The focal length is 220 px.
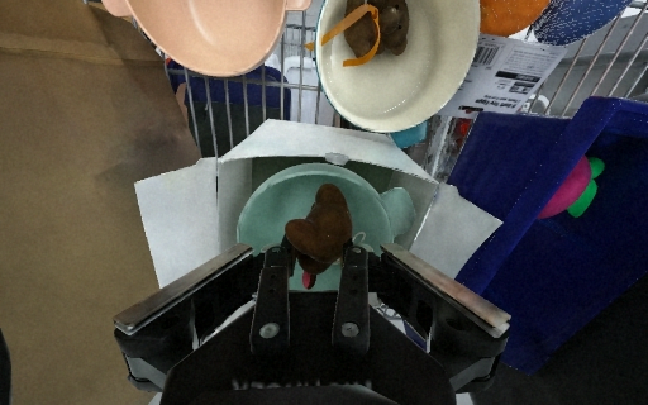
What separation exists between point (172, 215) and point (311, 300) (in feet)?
0.328

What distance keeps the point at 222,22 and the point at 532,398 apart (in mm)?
545

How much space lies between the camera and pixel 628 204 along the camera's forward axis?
0.191 metres

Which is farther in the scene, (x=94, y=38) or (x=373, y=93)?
(x=373, y=93)

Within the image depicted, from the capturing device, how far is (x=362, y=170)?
19.7 centimetres

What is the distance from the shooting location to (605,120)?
0.124m

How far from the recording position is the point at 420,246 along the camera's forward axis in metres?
0.163

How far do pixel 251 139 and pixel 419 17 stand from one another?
195mm

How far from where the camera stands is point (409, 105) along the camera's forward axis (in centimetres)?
23.6

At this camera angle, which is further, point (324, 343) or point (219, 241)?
point (219, 241)

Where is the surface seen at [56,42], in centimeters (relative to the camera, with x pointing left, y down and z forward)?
(17.0, -10.1, 13.9)

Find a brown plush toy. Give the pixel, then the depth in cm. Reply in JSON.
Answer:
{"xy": [317, 252], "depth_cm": 12.9}

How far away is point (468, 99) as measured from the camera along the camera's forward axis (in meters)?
0.231

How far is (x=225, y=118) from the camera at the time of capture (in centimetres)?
59.1

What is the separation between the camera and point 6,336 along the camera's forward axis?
133mm

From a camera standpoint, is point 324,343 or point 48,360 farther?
point 48,360

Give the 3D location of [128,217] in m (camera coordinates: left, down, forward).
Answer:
(0.165, 0.012, 0.185)

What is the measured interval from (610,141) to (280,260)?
12.55 inches
